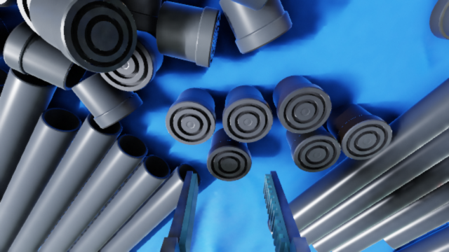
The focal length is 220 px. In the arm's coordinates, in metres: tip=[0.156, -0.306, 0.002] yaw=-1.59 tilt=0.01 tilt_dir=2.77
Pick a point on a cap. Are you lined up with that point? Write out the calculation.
Cap: at (229, 159)
Going straight down, the gripper lands at: (230, 166)
Gap right in the picture ≈ -0.001 m
Gap up in the picture ≈ 0.007 m
Picture right, in the arm's axes = (cos(yaw), sin(yaw)) = (cos(-1.59), sin(-1.59)) = (-0.019, -1.000)
Picture up, in the arm's axes = (-sin(yaw), cos(yaw)) = (1.000, -0.019)
Move = gap right × picture right + gap up × picture up = -0.001 × (-0.019, -1.000) + 0.007 × (1.000, -0.019) = (0.007, 0.001) m
New position = tip + move = (0.156, -0.306) + (0.007, 0.001) = (0.163, -0.305) m
Distance to move = √(0.007² + 0.001²) = 0.007 m
Lined up (within 0.02 m)? 0.007 < 0.02, so yes
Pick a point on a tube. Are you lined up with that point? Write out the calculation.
Tube: at (111, 180)
Going straight down, the gripper lands at: (230, 166)
Gap right in the picture ≈ -0.095 m
Gap up in the picture ≈ -0.019 m
Picture right, in the arm's axes = (cos(yaw), sin(yaw)) = (cos(-1.59), sin(-1.59)) = (-0.019, -1.000)
Picture up, in the arm's axes = (-sin(yaw), cos(yaw)) = (1.000, -0.019)
Move = gap right × picture right + gap up × picture up = -0.095 × (-0.019, -1.000) + (-0.019) × (1.000, -0.019) = (-0.017, 0.095) m
New position = tip + move = (0.156, -0.306) + (-0.017, 0.095) = (0.139, -0.211) m
Distance to move = √((-0.017)² + 0.095²) = 0.097 m
Lined up (within 0.02 m)? 0.097 ≥ 0.02, so no
